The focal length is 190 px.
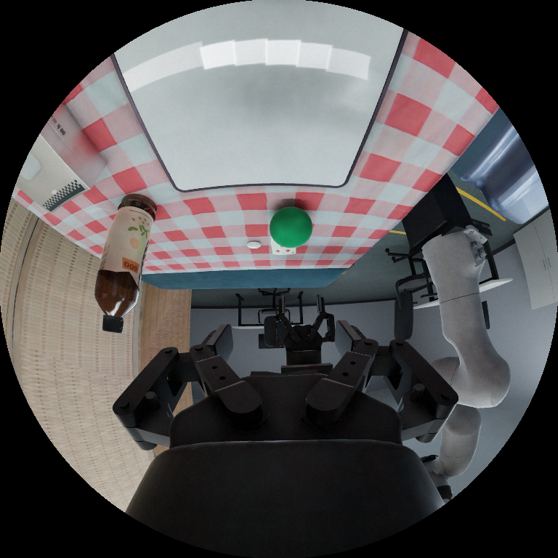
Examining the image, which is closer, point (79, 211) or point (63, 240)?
point (79, 211)

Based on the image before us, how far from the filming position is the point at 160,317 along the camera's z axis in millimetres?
746

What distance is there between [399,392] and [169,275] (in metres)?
0.64

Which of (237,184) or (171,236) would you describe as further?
(171,236)

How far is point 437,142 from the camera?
0.407 ft

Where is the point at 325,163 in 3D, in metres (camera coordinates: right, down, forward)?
(0.054, -0.132, 0.189)

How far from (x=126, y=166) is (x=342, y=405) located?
292 mm

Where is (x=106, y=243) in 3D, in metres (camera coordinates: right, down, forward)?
(-0.221, -0.046, 0.174)

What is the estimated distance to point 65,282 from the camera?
12.35 inches

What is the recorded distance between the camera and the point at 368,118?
125mm

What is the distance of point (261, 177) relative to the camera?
211 millimetres

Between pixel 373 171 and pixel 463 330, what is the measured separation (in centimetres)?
35.3

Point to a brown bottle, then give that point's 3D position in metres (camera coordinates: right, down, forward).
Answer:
[136,229], at (-0.184, -0.064, 0.197)

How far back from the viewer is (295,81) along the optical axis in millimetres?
96

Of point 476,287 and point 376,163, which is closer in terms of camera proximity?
point 376,163

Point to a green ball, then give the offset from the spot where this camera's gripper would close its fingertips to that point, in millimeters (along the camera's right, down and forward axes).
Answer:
(282, 227), offset (2, -111, 101)

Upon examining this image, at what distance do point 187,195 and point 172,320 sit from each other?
2.701 ft

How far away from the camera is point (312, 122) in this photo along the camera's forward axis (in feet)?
0.45

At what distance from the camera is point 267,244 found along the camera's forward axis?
0.39 metres
